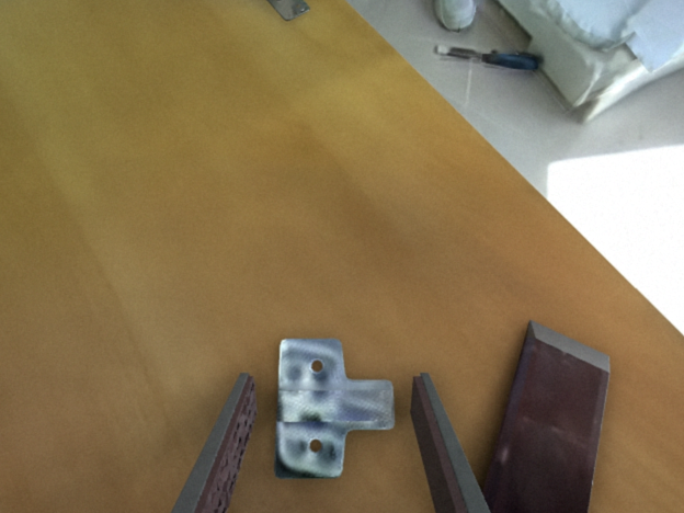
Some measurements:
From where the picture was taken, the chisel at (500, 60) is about 0.797 meters away.
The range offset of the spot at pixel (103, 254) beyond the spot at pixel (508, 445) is 0.032 meters.
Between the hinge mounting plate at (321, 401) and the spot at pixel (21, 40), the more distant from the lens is the spot at pixel (21, 40).
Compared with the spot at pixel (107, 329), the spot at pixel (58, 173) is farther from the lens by 0.024 meters.
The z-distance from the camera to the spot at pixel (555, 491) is 0.130 meters.
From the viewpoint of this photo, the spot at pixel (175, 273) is 0.165 meters away.
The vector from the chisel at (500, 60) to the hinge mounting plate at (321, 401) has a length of 0.924 meters.
